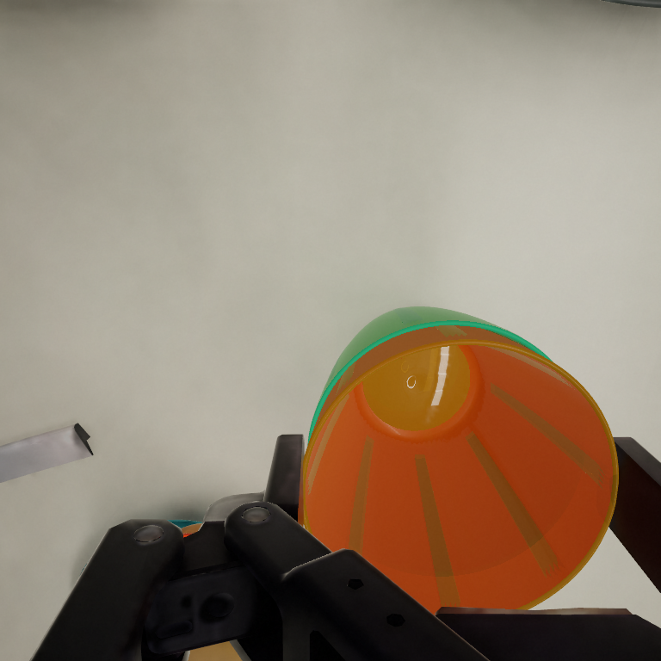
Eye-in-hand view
The distance from the camera to the spot at (132,387) is 25.7 cm.
From the lens, the spot at (511,11) is about 22.0 cm away.
Between the spot at (295,8) and the spot at (601,580), the one that comes first in depth is the spot at (295,8).
The spot at (311,397) has a depth from the camera of 25.8 cm.
The photo places the spot at (330,353) at a depth of 25.3 cm.
The camera depth at the spot at (106,280) is 24.6 cm.
